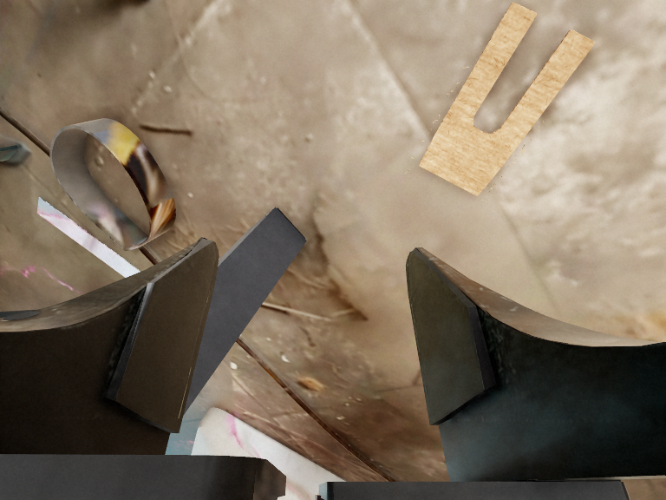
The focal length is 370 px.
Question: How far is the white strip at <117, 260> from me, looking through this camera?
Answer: 45.8 cm

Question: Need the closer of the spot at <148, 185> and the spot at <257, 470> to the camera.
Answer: the spot at <257, 470>

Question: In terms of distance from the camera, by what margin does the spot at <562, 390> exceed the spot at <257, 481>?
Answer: 3.2 cm

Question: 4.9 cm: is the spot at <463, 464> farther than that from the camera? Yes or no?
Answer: yes

